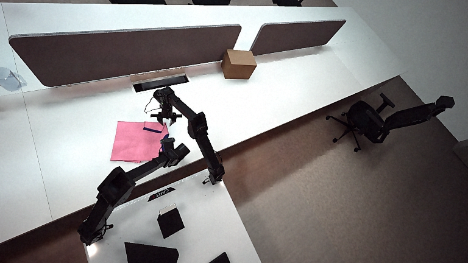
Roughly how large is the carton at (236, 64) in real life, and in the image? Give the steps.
True size ~ 28.7 cm
Opposite edges: (221, 63), (256, 66)
Apparent size = sqrt((256 - 221)**2 + (66 - 63)**2) = 35 px
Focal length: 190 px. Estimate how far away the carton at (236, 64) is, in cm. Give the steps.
Distance from the camera = focal length * true size / apparent size = 190 * 28.7 / 35 = 155.8 cm
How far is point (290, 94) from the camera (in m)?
1.707
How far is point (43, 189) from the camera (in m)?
0.854
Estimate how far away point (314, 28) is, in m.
1.846
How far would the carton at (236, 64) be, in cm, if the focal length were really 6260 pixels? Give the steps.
Distance from the camera = focal length * true size / apparent size = 6260 * 28.7 / 35 = 5133.2 cm
